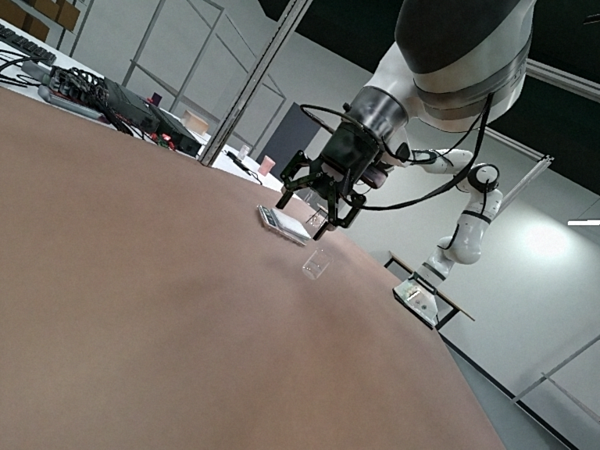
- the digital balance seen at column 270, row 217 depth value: 72.2 cm
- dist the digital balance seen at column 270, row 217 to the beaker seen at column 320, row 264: 26.9 cm
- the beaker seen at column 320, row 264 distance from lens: 54.2 cm
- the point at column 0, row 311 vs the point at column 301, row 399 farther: the point at column 301, row 399
